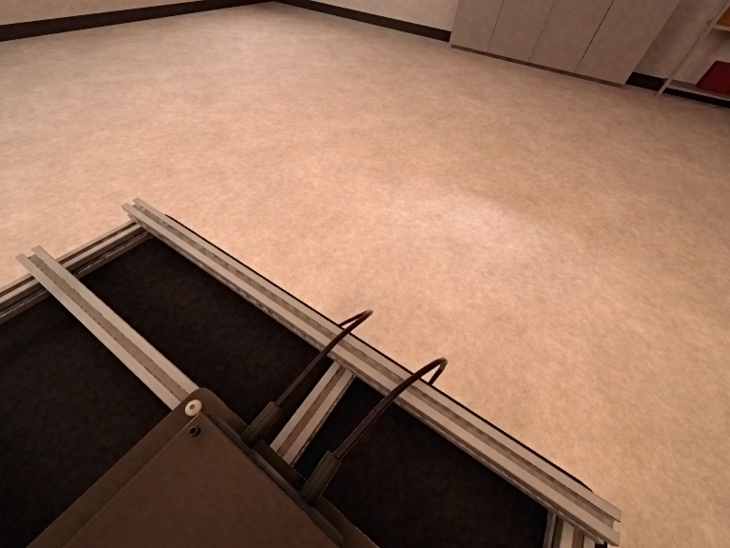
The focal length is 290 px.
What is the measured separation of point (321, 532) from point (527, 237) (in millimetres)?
1466

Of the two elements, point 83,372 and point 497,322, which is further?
point 497,322

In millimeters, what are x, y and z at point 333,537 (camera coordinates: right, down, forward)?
(-13, 107, 118)

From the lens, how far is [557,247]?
130.3 cm

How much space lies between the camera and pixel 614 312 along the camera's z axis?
1.10 metres

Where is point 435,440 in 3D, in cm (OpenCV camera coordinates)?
(5.5, 12.9, 22.4)

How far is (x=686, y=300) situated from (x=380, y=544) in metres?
1.61

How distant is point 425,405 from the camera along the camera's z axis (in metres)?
0.20

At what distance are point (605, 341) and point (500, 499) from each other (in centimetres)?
110.8

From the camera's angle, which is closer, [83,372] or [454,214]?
[83,372]

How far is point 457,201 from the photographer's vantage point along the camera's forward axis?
1.47 metres

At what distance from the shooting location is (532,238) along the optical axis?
1333 mm

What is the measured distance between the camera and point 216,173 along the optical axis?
1.48 metres

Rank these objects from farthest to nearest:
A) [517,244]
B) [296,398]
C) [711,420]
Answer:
1. [517,244]
2. [711,420]
3. [296,398]

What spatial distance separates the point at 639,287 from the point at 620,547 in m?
0.94

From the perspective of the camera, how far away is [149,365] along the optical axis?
213 mm

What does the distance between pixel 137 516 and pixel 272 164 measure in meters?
1.67

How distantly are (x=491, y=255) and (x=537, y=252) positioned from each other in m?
0.22

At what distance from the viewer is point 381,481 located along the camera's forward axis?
205 mm

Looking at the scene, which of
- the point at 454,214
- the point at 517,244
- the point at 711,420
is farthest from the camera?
the point at 454,214

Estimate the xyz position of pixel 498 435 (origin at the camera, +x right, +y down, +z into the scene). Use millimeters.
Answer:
(90, 108, 194)

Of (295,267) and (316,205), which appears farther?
(316,205)

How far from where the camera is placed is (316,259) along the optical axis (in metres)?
1.16
